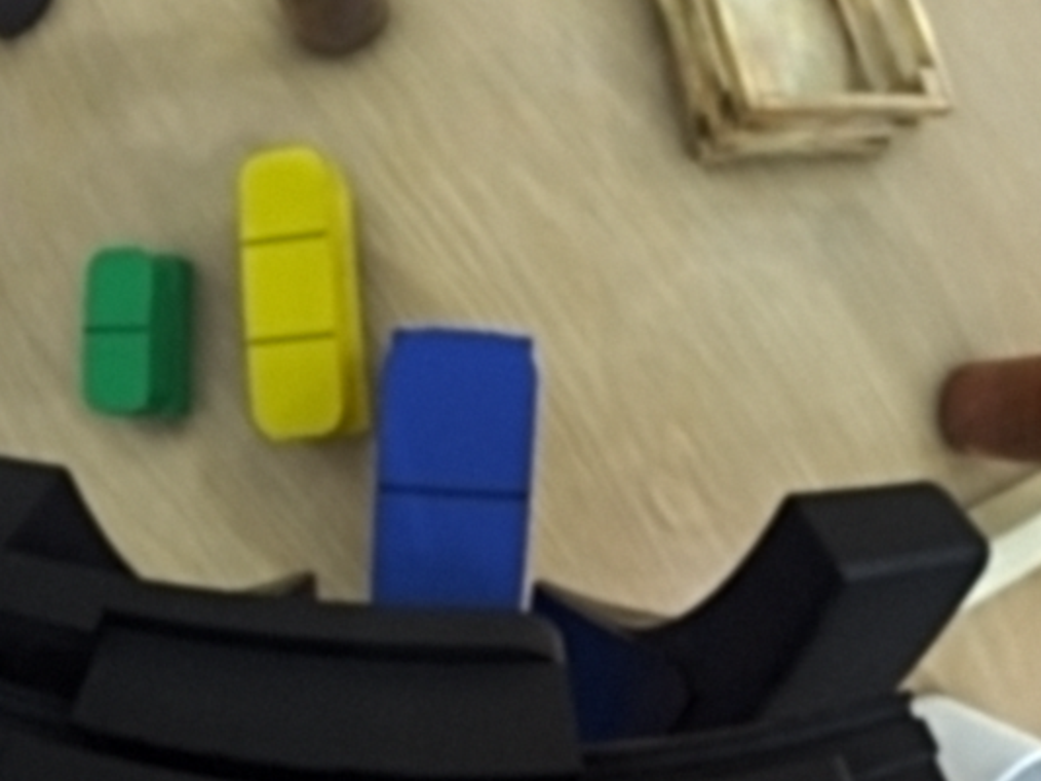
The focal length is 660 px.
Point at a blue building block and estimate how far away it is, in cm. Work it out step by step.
Position in the image: (488, 386)
Opposite edges: (376, 463), (531, 473)
Size in the image = √((531 − 376)² + (473 − 463)²) = 155 px
Physical size ≈ 2.8 cm
Depth = focal length × physical size / size in the image = 660 × 2.8 / 155 = 11.9 cm
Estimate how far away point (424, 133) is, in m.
0.27
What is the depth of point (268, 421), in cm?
19.5
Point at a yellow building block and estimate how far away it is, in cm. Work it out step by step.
Position in the image: (293, 267)
Opposite edges: (288, 150), (313, 435)
Size in the image = √((313 − 288)² + (435 − 150)²) = 286 px
Physical size ≈ 9.2 cm
Depth = focal length × physical size / size in the image = 660 × 9.2 / 286 = 21.2 cm
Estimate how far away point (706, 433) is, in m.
0.25
